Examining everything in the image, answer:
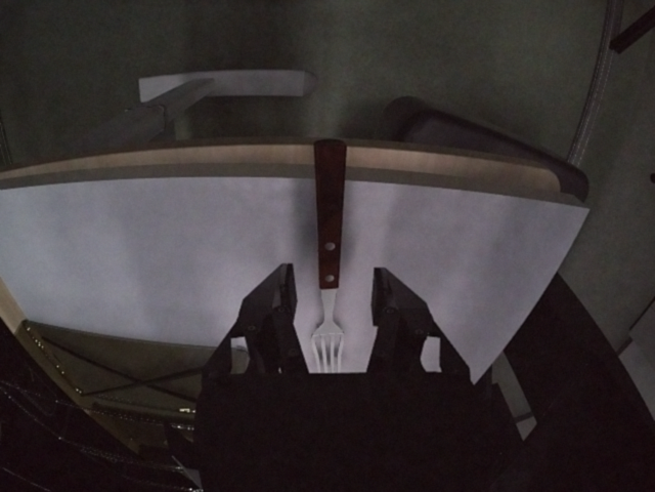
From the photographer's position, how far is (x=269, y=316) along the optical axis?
0.125 metres

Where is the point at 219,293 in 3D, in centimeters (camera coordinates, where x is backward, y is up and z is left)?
(-21.0, -3.3, 7.6)

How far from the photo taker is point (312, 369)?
28.1cm

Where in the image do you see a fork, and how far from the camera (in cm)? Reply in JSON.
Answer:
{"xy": [334, 154], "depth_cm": 14.9}

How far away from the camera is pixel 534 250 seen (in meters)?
0.214

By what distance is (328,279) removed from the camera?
0.199 meters

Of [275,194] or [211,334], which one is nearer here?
[275,194]

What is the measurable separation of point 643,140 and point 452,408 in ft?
5.514

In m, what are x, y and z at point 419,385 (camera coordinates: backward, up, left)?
(-0.072, -0.035, -0.023)

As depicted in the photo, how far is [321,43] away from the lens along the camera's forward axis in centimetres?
62.3

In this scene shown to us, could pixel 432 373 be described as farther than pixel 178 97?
No

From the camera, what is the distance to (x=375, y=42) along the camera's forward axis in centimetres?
63.2

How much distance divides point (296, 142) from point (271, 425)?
151mm

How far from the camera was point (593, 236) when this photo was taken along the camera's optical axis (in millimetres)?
1169

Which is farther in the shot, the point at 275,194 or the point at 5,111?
the point at 5,111

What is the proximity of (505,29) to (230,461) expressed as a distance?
0.972 m

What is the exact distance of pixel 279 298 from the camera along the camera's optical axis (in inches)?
6.11

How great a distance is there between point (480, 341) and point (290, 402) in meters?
0.280
